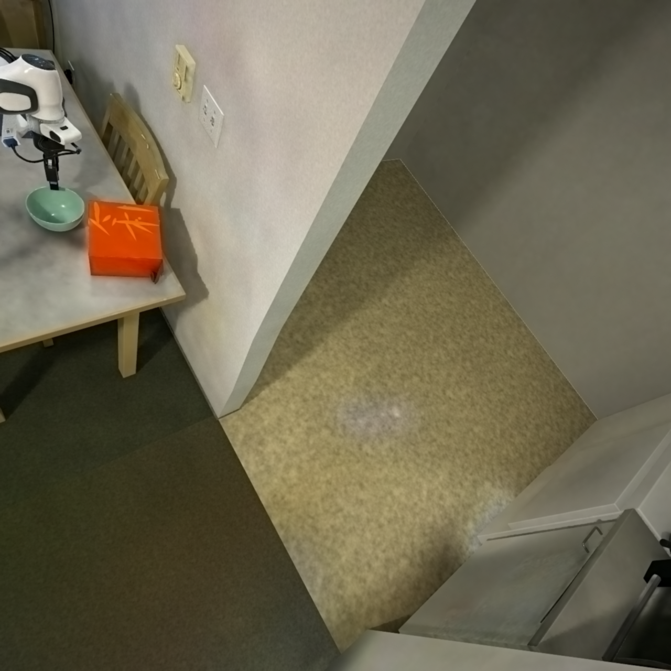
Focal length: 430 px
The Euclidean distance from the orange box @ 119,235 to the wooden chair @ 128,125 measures 0.50 m.
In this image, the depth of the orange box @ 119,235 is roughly 1.31 m.
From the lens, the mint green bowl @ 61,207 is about 1.37 m away.
